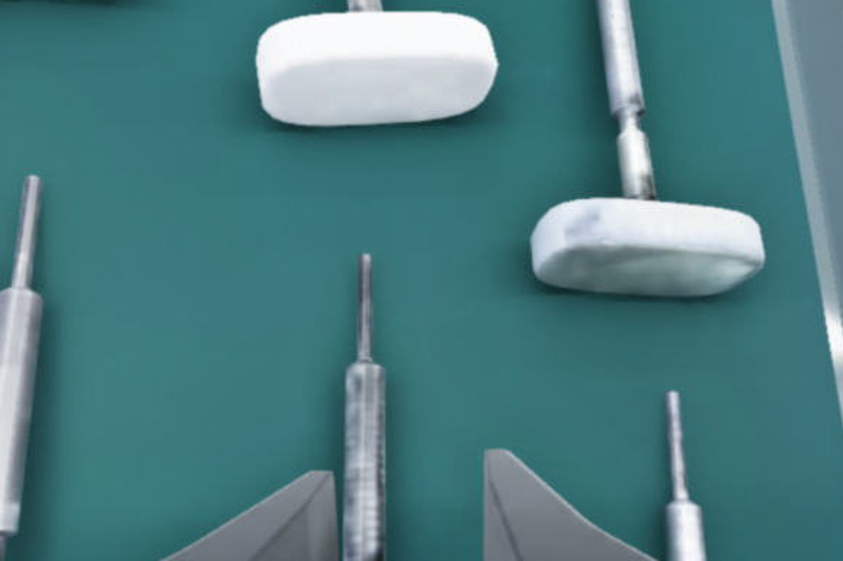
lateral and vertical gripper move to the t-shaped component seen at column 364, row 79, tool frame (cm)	0.9 left and 4.7 up
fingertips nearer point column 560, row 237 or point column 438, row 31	point column 560, row 237
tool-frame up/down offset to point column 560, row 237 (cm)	2.4 up
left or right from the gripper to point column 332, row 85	left
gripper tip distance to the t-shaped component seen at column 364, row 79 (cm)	6.4
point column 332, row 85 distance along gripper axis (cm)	4.2
